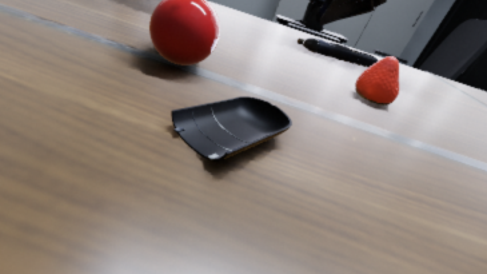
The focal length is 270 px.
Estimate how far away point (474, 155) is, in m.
0.239
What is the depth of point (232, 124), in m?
0.166
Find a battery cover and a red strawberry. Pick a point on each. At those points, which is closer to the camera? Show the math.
Battery cover: pixel (251, 128), depth ≈ 16.7 cm
Red strawberry: pixel (384, 74), depth ≈ 27.6 cm
Depths: 16.7 < 27.6
Closer to the camera: battery cover
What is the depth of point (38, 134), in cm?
11.6
